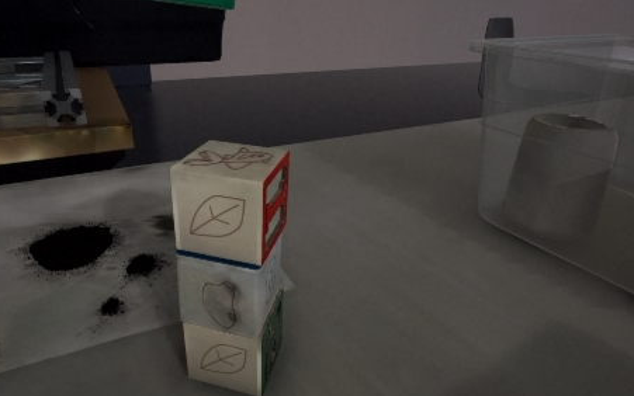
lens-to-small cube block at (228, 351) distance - 14.9 centimeters
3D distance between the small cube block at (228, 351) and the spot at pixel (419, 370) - 8.0 centimeters
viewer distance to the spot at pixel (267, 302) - 15.1 centimeters
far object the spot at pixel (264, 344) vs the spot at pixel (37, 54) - the spot at pixel (37, 54)
